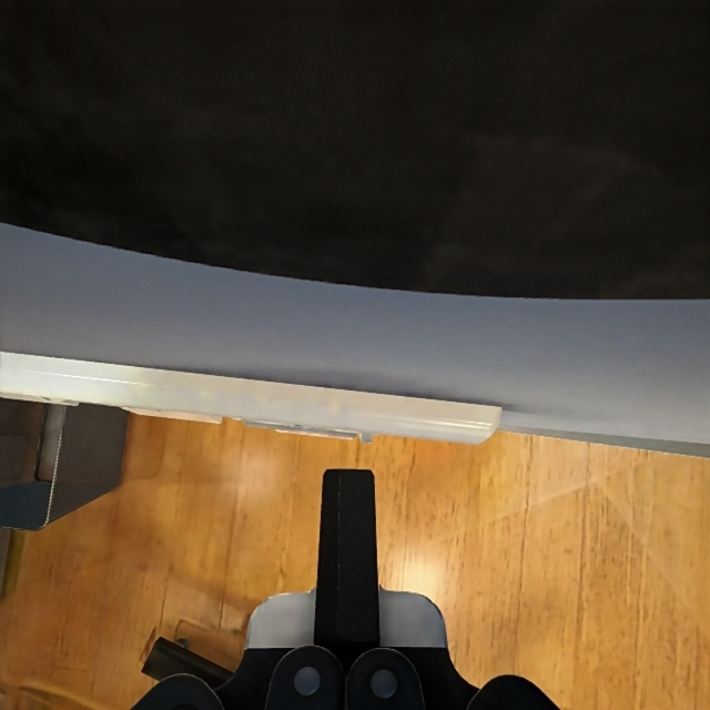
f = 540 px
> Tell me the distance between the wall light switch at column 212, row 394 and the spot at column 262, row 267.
13.8 inches.
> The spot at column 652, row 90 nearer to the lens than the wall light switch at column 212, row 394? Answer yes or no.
No.
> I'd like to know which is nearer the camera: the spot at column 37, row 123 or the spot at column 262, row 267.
The spot at column 37, row 123.
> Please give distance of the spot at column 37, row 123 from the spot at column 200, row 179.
2.8 inches.
